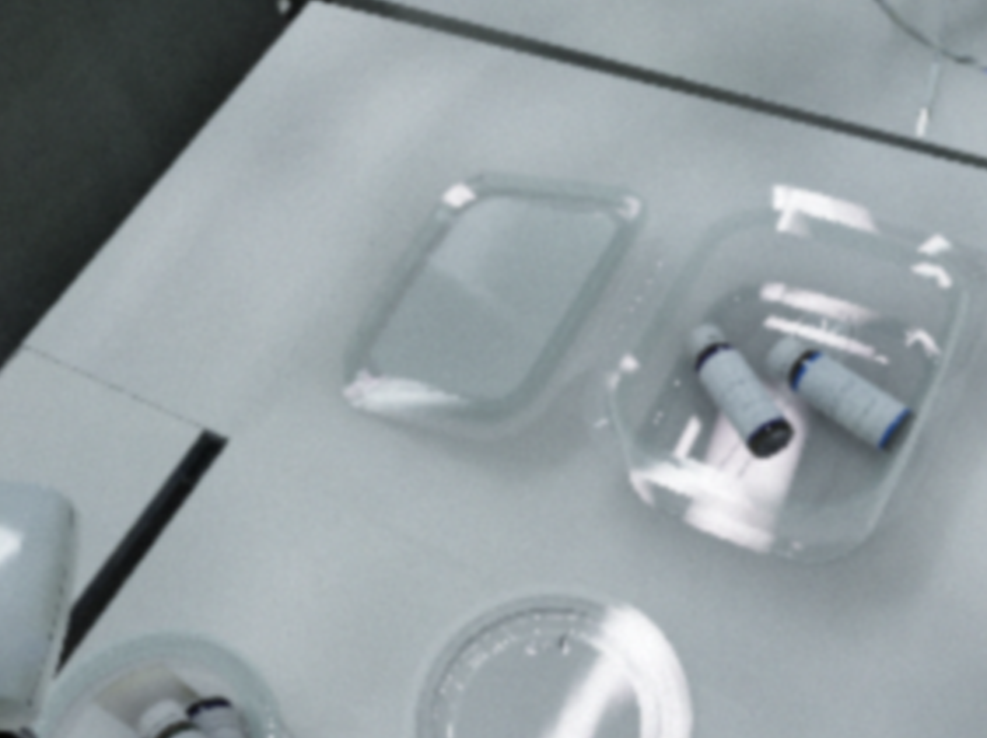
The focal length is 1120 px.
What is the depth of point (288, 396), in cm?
64.6
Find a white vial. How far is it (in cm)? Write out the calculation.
Pixel: (722, 382)
Opposite edges: (707, 347), (780, 452)
Size in pixels = sqrt((780 - 707)^2 + (452 - 347)^2) = 128 px
Actual size ≈ 6.7 cm
Distance from the camera = focal length * actual size / size in pixels = 1120 * 6.7 / 128 = 58.6 cm
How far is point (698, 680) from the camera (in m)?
0.524
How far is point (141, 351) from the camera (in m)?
0.683
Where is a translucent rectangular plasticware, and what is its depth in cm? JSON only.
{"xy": [491, 281], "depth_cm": 63.2}
